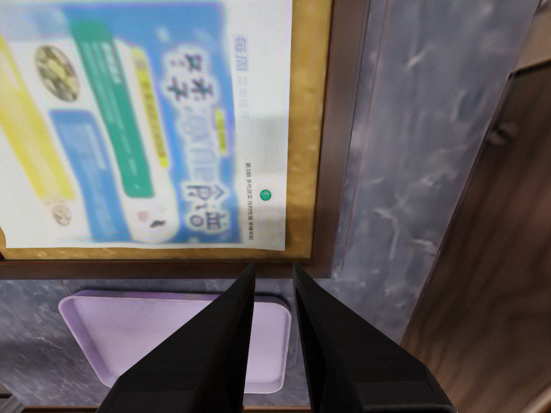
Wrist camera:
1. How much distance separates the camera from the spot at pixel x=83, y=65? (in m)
Relative to the camera, the spot at pixel x=83, y=65 sits at a depth of 0.123 metres.
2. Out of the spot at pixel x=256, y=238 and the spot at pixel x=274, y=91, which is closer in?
Between the spot at pixel x=256, y=238 and the spot at pixel x=274, y=91, the one more in the foreground is the spot at pixel x=274, y=91.
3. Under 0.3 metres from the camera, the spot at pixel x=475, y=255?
yes
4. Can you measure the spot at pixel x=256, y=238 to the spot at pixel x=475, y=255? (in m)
The distance separating the spot at pixel x=256, y=238 and the spot at pixel x=475, y=255 is roughly 0.226 metres.
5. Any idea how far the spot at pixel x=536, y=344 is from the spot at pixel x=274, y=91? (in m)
As the crow flies, the spot at pixel x=536, y=344 to the spot at pixel x=274, y=91 is 0.287 metres.
